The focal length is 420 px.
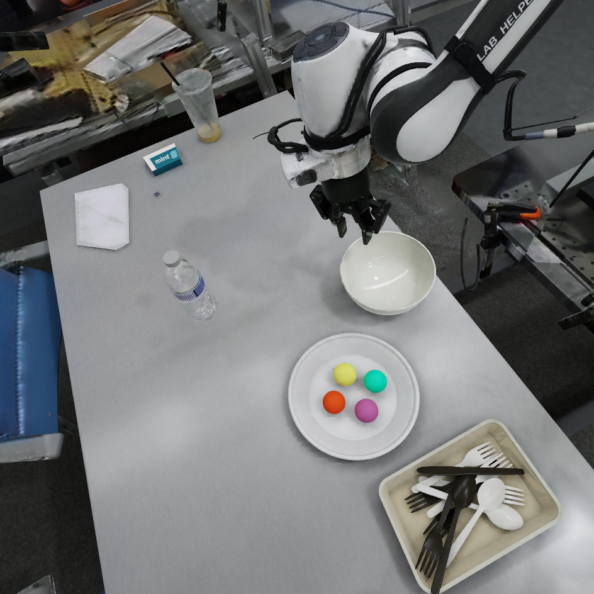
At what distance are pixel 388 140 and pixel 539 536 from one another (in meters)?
0.596

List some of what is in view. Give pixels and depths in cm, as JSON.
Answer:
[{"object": "plastic cup", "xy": [205, 121], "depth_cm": 107.7}, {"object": "white bowl", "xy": [399, 257], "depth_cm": 85.1}, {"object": "clear plastic water bottle", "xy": [193, 287], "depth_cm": 75.0}, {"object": "orange-red ball", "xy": [330, 406], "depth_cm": 70.7}, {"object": "white plastic spoon", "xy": [506, 517], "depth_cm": 61.4}, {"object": "white napkin", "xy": [108, 206], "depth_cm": 105.7}]

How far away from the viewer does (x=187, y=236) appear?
0.981 m

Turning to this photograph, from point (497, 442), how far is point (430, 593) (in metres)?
0.243

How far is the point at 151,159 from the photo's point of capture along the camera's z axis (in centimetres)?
110.4

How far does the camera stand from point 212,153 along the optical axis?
1.118 meters

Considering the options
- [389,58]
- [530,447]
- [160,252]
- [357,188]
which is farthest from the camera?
[160,252]

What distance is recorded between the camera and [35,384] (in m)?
0.997

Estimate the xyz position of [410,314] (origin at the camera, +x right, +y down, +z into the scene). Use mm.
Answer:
(219, 34, 815)

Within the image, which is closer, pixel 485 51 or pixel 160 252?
pixel 485 51

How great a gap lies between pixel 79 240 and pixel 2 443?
1.543 feet

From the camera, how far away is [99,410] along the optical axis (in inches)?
31.16

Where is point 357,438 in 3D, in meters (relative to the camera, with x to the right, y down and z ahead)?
(0.102, 0.238, 0.711)

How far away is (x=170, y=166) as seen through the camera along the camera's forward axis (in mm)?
1096

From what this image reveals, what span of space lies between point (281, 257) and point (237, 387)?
0.982 feet

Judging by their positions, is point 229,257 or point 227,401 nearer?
point 227,401

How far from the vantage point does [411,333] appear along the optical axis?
2.614 ft

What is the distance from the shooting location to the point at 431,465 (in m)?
0.675
